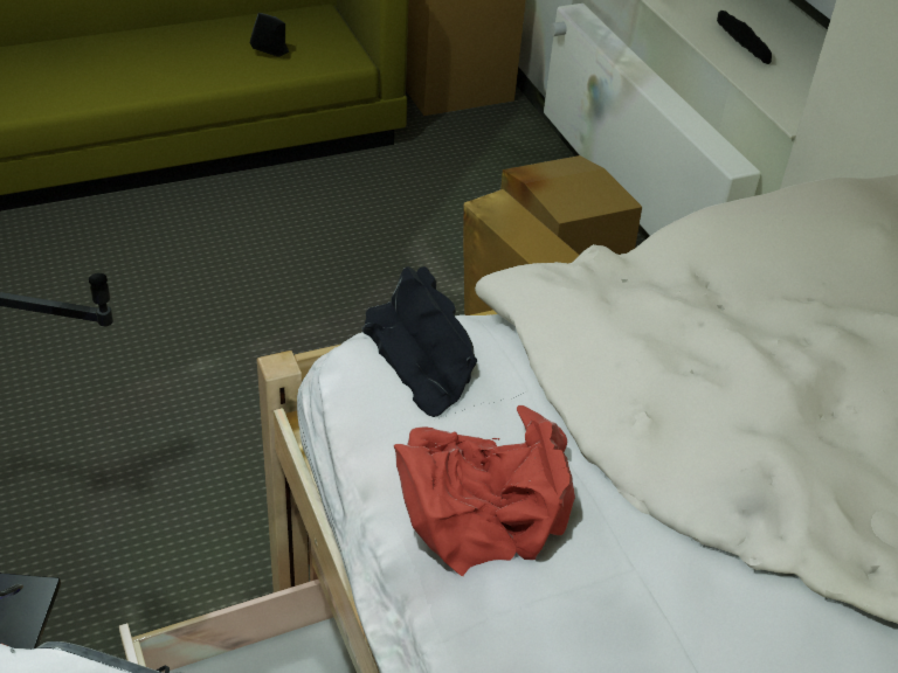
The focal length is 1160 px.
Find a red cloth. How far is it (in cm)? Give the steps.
Location: (446, 485)
Edges: (407, 508), (571, 473)
Apparent size = √((571 - 407)² + (508 - 473)²) = 168 px
Physical size ≈ 22.6 cm
Depth = focal length · physical size / apparent size = 1160 · 22.6 / 168 = 156.0 cm
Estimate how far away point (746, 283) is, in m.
1.969
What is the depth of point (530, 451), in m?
1.586
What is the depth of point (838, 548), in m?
1.576
